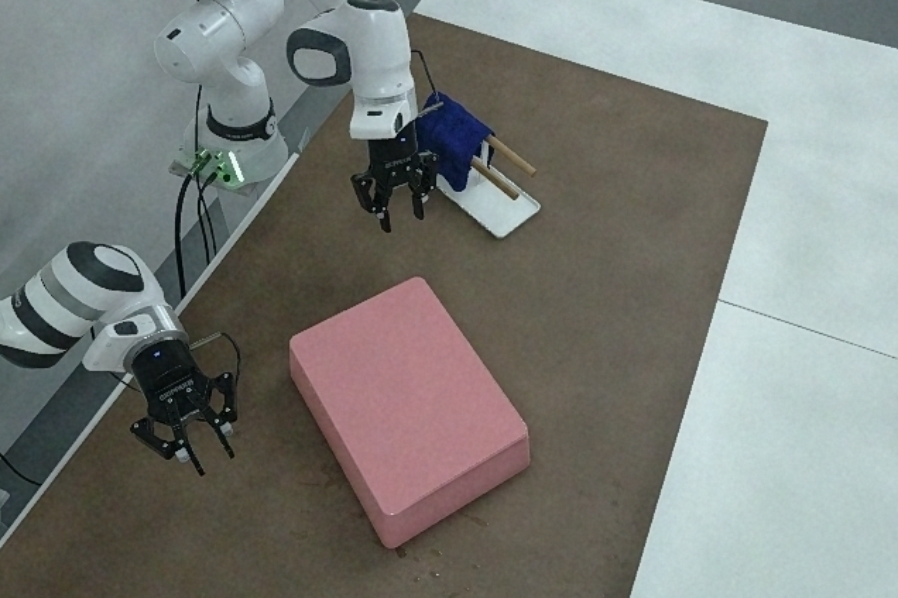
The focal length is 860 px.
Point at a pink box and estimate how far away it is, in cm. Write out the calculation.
Location: (434, 398)
Endpoints: (356, 304), (465, 504)
Apparent span = sqrt((465 - 356)**2 + (504 - 304)**2) = 228 px
Physical span ~ 32.7 cm
Distance from the camera = focal length * physical span / apparent span = 860 * 32.7 / 228 = 123.3 cm
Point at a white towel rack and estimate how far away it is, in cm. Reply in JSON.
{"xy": [506, 202], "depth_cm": 155.9}
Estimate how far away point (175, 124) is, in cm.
219.2
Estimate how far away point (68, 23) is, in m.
1.731
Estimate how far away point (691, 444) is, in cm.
128.3
